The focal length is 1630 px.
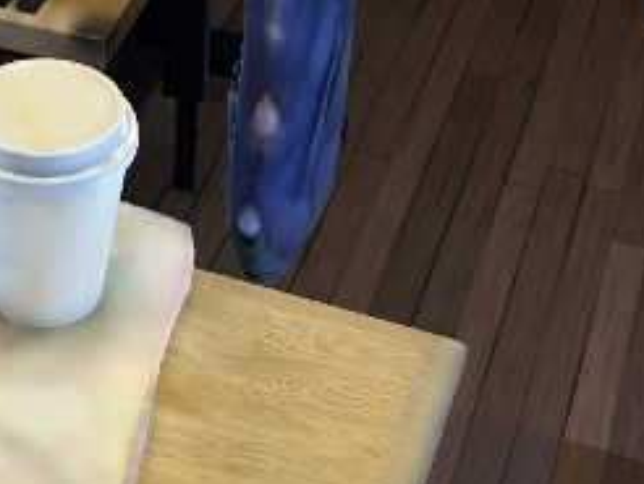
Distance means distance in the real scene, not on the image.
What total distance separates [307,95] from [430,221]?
4.396 feet

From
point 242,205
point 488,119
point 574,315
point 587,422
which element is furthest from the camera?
point 488,119

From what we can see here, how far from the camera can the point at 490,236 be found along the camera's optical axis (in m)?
2.33

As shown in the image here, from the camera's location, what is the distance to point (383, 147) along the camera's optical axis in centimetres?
246.1

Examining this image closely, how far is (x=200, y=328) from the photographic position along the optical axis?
0.85 metres

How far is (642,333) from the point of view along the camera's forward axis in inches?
86.91

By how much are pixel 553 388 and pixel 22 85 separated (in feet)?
4.68

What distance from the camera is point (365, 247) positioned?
2.29 meters

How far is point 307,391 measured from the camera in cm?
82.2

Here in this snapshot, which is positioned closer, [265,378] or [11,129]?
[11,129]

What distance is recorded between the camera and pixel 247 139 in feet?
3.32

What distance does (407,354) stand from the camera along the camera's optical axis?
2.783 ft

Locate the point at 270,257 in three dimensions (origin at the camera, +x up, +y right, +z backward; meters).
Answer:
(-0.010, -0.033, -1.037)

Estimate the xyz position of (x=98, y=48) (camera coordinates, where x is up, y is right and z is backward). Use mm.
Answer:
(133, -154, -1112)

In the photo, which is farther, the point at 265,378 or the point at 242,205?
the point at 242,205

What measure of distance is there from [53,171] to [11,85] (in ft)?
0.20

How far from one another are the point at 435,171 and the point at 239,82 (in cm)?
142.6
